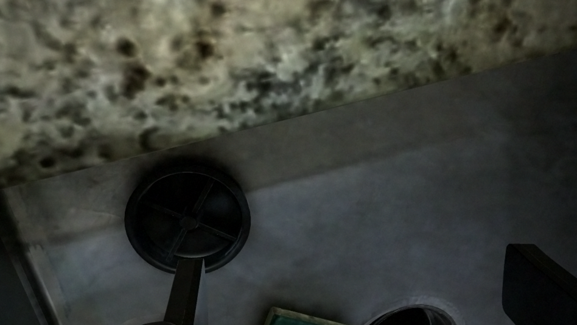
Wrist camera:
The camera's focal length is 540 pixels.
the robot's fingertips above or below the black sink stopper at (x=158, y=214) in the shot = below
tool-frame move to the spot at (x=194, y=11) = left by 4.9 cm, up by 7.8 cm, forward by 4.4 cm
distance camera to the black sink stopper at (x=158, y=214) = 36.5 cm
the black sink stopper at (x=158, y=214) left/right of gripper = left
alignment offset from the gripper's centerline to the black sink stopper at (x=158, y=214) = left by 8.9 cm, down by 5.1 cm
